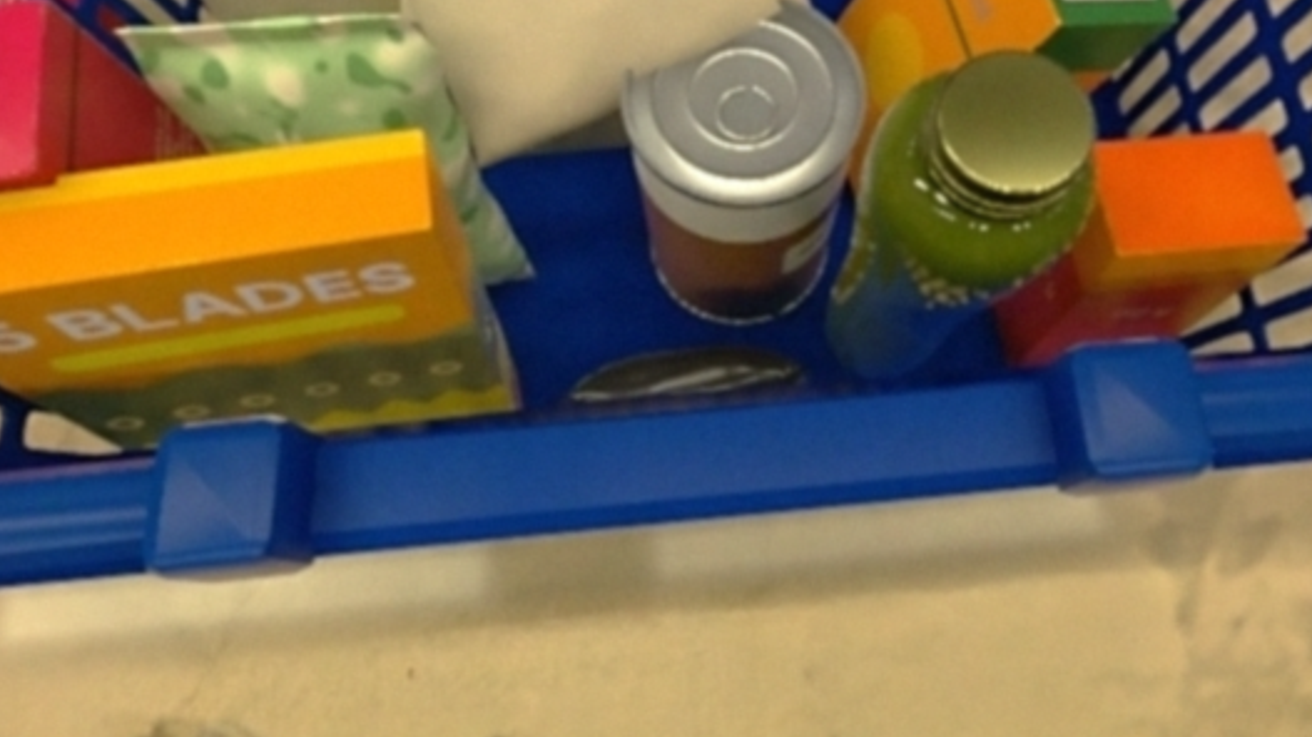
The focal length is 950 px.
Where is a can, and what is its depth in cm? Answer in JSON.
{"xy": [718, 165], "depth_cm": 25.3}
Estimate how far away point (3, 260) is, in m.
0.182
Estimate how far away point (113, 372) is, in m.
0.217
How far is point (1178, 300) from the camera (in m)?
0.283
